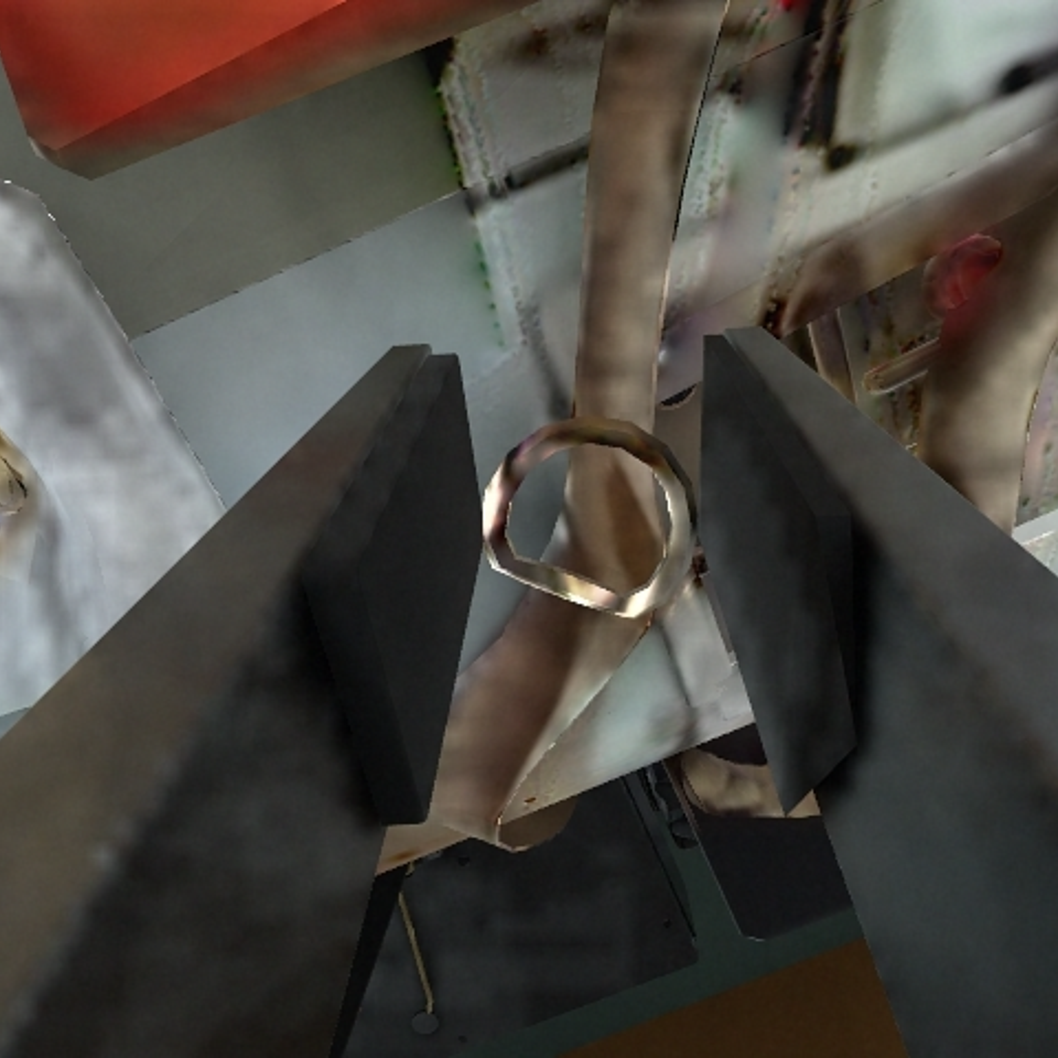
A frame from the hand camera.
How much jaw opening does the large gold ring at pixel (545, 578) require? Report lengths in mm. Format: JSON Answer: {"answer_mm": 25}
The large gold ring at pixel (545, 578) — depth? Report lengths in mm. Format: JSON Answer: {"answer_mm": 83}
